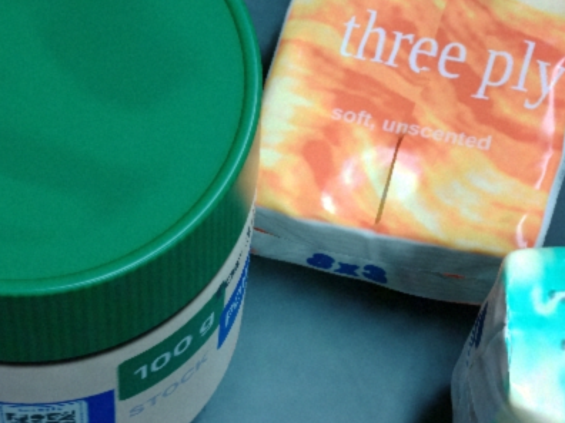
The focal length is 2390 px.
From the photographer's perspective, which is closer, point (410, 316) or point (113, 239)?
point (113, 239)

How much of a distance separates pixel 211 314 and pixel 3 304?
47mm

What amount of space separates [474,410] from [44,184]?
86 mm

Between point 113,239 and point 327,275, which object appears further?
point 327,275

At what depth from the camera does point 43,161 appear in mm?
328

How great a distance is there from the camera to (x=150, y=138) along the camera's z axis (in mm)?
330

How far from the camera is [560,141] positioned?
390 mm

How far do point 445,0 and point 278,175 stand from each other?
1.66 inches

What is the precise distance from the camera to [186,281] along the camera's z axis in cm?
33.7

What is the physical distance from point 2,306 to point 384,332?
4.12 inches

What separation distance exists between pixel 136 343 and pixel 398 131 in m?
0.071

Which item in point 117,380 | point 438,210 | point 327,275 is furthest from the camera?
point 327,275

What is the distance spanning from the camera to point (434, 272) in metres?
0.395

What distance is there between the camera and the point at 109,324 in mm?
333

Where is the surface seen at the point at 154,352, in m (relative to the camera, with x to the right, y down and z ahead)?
(-0.019, 0.021, 0.351)

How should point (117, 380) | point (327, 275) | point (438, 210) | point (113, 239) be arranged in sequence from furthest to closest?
1. point (327, 275)
2. point (438, 210)
3. point (117, 380)
4. point (113, 239)

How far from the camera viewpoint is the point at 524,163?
38.8 centimetres

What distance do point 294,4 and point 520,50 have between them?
40 millimetres

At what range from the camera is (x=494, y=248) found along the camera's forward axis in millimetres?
383

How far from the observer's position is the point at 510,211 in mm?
384

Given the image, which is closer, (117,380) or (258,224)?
(117,380)

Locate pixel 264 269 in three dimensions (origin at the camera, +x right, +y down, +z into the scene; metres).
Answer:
(-0.003, 0.010, 0.414)

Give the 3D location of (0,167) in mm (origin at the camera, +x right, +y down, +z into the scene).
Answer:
(-39, -6, 327)
